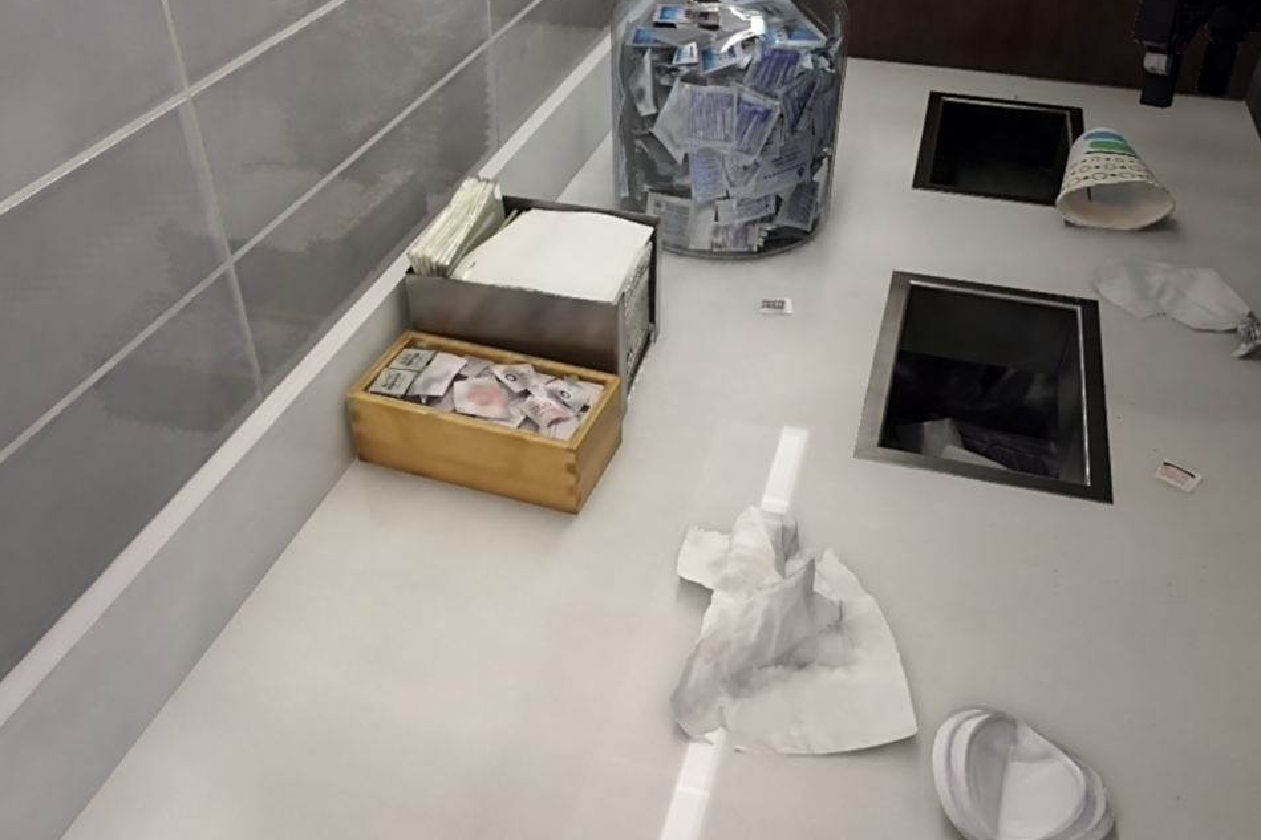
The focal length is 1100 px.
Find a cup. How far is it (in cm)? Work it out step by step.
Pixel: (1119, 199)
Opposite edges: (1070, 221), (1141, 160)
Apparent span = √((1141 - 1070)² + (221 - 160)²) = 94 px
True span ≈ 9.7 cm
Depth = focal length × true span / apparent span = 1100 × 9.7 / 94 = 113.5 cm
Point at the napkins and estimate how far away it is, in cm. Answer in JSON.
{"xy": [438, 243], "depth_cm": 82.6}
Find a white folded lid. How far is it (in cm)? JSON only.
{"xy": [992, 767], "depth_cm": 59.8}
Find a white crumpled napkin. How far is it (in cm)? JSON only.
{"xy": [826, 656], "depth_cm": 66.3}
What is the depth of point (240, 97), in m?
0.632
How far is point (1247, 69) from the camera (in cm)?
136.9
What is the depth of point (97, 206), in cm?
53.9
